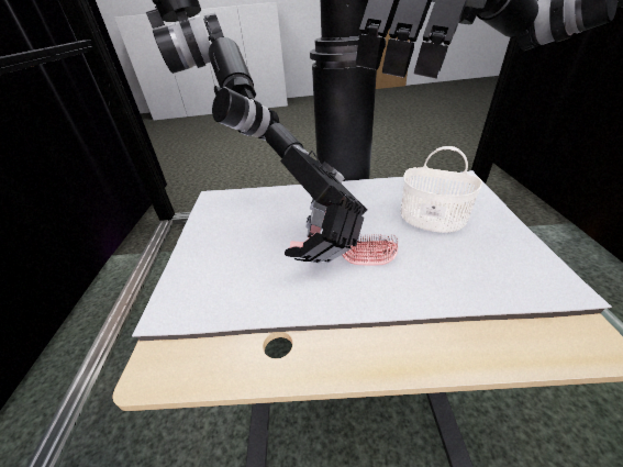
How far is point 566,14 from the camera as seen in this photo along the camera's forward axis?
0.659 meters

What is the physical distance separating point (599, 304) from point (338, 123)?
65.3 cm

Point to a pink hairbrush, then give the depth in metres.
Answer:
(369, 257), 0.615 metres

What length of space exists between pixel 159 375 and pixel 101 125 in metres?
1.760

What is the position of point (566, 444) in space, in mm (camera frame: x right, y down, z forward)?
(775, 644, 913)

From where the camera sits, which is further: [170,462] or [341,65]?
[170,462]

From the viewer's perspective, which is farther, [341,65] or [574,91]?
[574,91]

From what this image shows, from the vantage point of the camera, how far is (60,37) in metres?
1.460

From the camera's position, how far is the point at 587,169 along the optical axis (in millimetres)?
1558

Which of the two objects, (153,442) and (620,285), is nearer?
(153,442)

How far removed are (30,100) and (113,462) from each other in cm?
146.3

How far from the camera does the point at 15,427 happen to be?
1.029 m

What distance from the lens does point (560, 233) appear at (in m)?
1.692

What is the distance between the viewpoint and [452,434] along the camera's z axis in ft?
3.041

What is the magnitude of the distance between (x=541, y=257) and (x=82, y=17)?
74.56 inches

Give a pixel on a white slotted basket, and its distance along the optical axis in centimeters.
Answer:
(433, 214), 65.3 centimeters

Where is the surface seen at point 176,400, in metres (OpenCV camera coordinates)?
(-0.202, 0.250, 0.439)

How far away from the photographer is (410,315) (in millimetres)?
510

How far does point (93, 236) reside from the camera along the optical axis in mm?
1587
